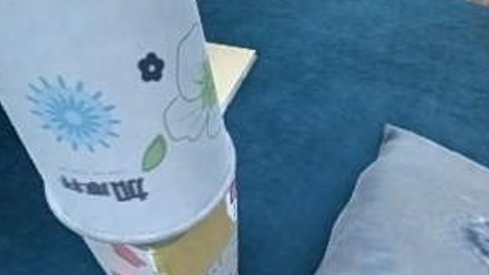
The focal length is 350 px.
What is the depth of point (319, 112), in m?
0.394
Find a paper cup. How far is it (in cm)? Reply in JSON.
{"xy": [104, 14], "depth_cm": 7.1}
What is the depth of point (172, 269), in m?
0.142
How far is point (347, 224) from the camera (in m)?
0.239
